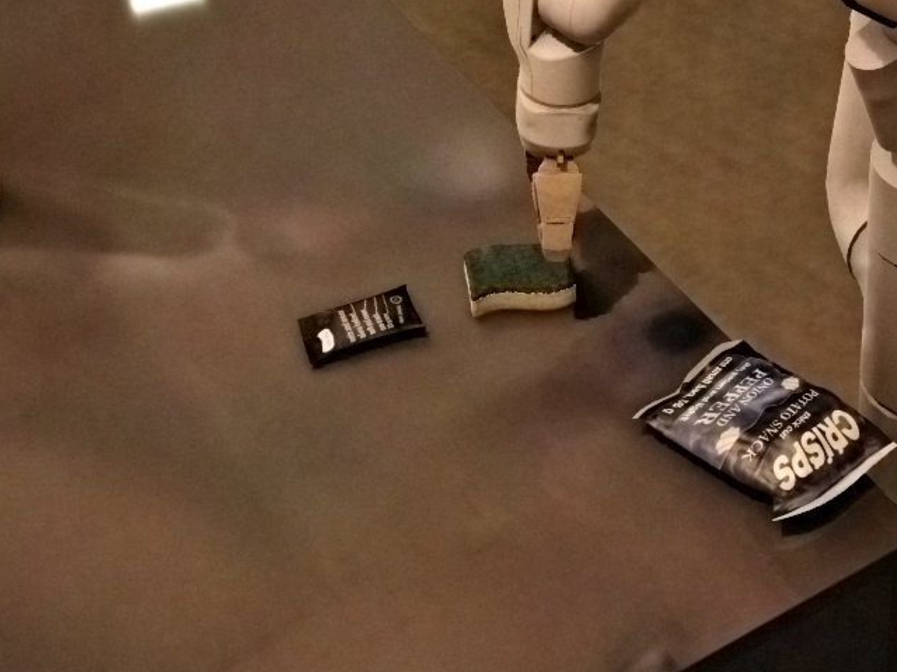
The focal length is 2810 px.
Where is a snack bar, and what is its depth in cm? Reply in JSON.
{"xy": [387, 318], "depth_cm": 282.0}
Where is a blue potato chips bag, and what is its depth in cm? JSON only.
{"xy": [817, 441], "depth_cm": 265.7}
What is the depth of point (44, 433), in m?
2.738
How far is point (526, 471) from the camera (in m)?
2.688
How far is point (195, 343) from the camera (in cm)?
282.2
